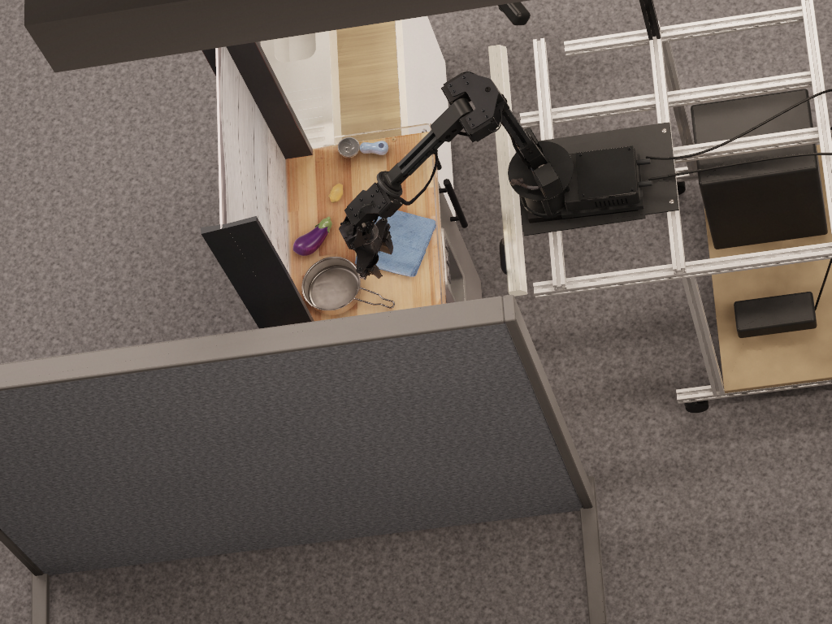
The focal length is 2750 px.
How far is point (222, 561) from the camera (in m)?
5.006
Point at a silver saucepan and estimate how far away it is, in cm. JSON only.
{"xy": [340, 276], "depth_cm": 451.5}
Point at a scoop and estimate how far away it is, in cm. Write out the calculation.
Location: (379, 148)
Edge pixels: (338, 147), (388, 147)
Span in the image = 388 - 338 = 50 px
True span ≈ 8.7 cm
Distance = focal length * true span / span in the image = 2750 * 8.7 / 50 = 478.5 cm
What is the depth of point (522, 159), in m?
4.344
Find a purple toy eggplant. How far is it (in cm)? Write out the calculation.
Location: (308, 240)
Edge pixels: (295, 252), (331, 226)
Span in the image = sqrt((331 - 295)^2 + (252 - 226)^2) = 44 px
True span ≈ 7.4 cm
Distance = focal length * true span / span in the image = 2750 * 7.4 / 44 = 462.5 cm
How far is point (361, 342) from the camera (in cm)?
420.3
